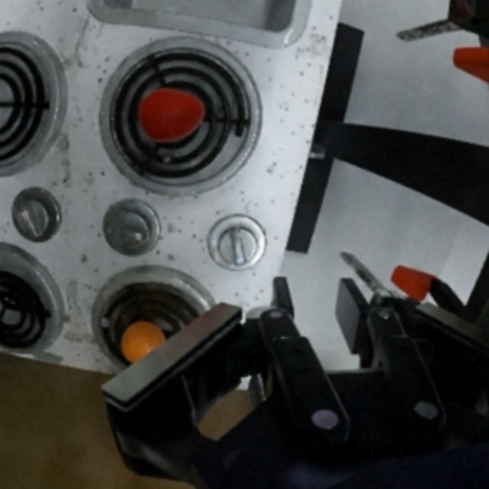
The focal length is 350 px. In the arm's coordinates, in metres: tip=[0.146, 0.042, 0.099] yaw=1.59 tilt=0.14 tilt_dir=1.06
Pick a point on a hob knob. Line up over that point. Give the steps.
Hob knob: at (231, 244)
Going straight down, the gripper lands at: (266, 213)
Offset right in the image ≈ -0.031 m
Offset up in the image ≈ -0.023 m
Image right, in the arm's axes = (cos(yaw), sin(yaw)) = (cos(1.59), sin(1.59)) = (-0.019, 1.000)
Image up, in the arm's axes = (-sin(yaw), cos(yaw)) = (-1.000, -0.019)
Move = offset right * image right + offset up * image up = -0.031 * (-0.019, 1.000) + (-0.023) * (-1.000, -0.019) = (0.024, -0.031) m
Target = tip + move = (0.146, 0.042) + (0.024, -0.031) = (0.170, 0.011) m
Length of the move = sqrt(0.024^2 + (-0.031)^2) = 0.039 m
Lined up already (within 0.02 m)? 0.039 >= 0.02, so no
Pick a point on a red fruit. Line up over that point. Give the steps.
Red fruit: at (185, 114)
Going straight down, the gripper lands at: (266, 213)
Offset right in the image ≈ -0.064 m
Offset up in the image ≈ 0.087 m
Image right, in the arm's axes = (cos(yaw), sin(yaw)) = (cos(1.59), sin(1.59)) = (-0.019, 1.000)
Image up, in the arm's axes = (-sin(yaw), cos(yaw)) = (-1.000, -0.019)
Move = offset right * image right + offset up * image up = -0.064 * (-0.019, 1.000) + 0.087 * (-1.000, -0.019) = (-0.086, -0.066) m
Target = tip + move = (0.146, 0.042) + (-0.086, -0.066) = (0.060, -0.024) m
Length of the move = sqrt((-0.086)^2 + (-0.066)^2) = 0.108 m
Lined up already (within 0.02 m)? 0.108 >= 0.02, so no
